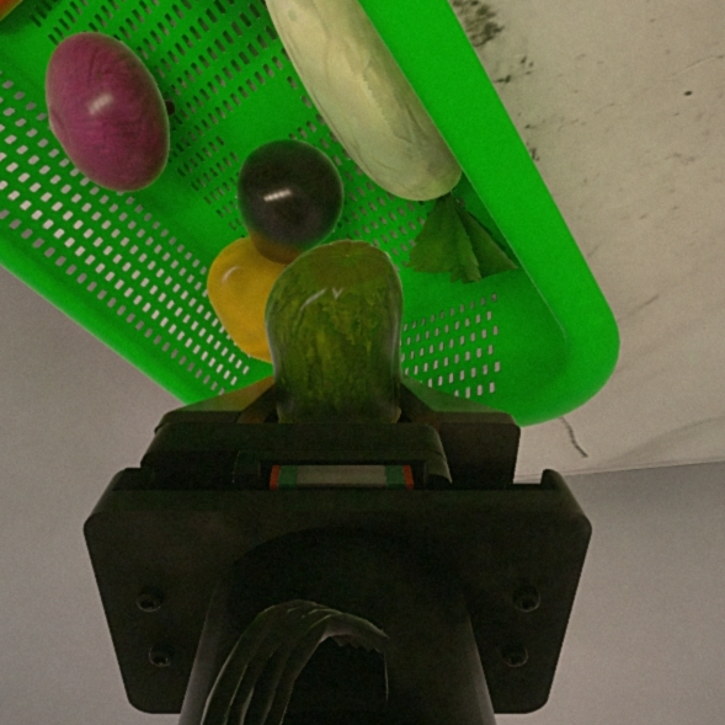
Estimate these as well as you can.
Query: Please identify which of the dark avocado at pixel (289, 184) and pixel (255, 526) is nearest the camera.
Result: Pixel (255, 526)
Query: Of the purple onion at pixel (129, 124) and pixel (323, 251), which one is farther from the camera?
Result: The purple onion at pixel (129, 124)
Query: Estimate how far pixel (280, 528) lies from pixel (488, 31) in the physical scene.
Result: 22.7 cm
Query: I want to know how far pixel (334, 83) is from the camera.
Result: 19.6 cm
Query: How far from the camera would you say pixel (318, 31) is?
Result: 18.4 cm
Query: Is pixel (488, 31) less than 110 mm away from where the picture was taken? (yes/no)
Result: No
